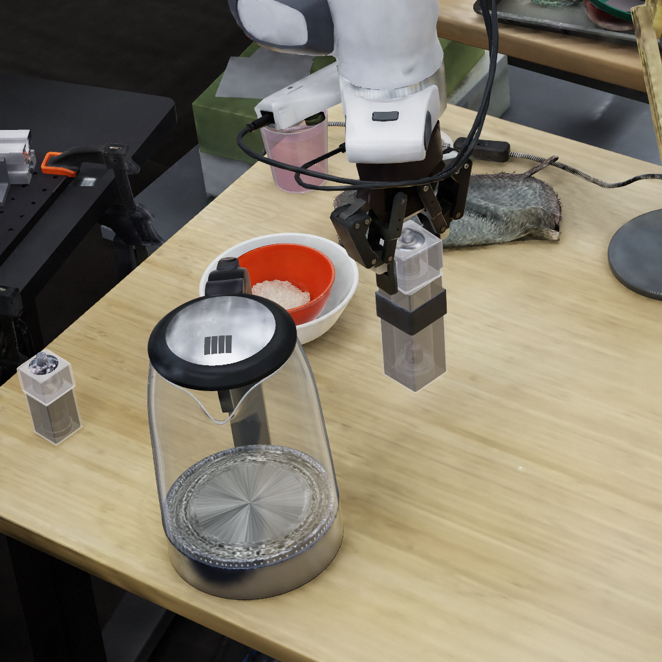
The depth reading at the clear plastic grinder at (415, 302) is 6.3ft.
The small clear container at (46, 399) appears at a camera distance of 6.7ft.
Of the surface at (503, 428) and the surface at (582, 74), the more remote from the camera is the surface at (582, 74).
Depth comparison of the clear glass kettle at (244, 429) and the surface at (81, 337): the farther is the surface at (81, 337).
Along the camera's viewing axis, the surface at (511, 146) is 7.8ft out.
